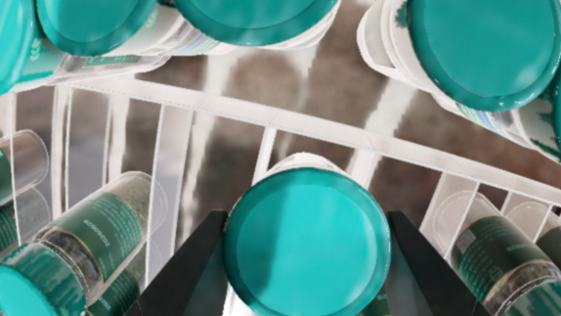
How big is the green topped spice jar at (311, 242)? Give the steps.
Actual size ~ 4.1 cm
Edge pixels: (247, 307), (365, 189)
Apparent size = sqrt((365 - 247)**2 + (307 - 189)**2) = 167 px
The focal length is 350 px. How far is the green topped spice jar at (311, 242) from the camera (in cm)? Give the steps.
Depth = focal length * actual size / apparent size = 350 * 4.1 / 167 = 8.6 cm
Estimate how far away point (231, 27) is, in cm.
6.9
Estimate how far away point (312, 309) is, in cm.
8.4
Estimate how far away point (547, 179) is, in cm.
19.4
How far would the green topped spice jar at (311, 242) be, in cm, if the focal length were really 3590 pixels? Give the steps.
Depth = focal length * actual size / apparent size = 3590 * 4.1 / 167 = 88.1 cm
